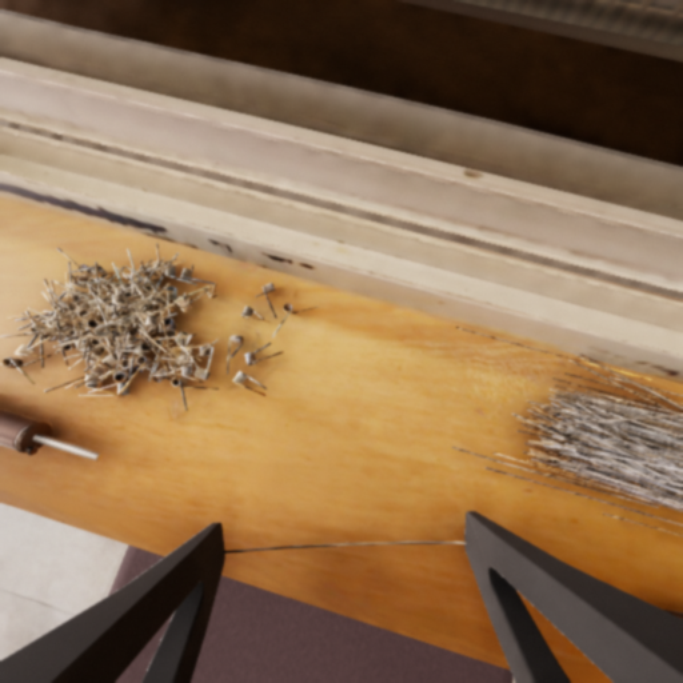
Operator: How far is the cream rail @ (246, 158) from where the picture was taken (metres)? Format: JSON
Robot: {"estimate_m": 0.105}
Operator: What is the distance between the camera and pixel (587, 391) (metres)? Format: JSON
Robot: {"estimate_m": 0.118}
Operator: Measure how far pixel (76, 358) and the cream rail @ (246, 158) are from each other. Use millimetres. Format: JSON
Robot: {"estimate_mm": 109}
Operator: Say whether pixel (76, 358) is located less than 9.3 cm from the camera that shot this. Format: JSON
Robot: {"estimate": false}
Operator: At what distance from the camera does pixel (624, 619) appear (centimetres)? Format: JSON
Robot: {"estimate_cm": 4.7}
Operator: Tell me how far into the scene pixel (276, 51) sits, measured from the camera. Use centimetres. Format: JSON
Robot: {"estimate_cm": 16.6}
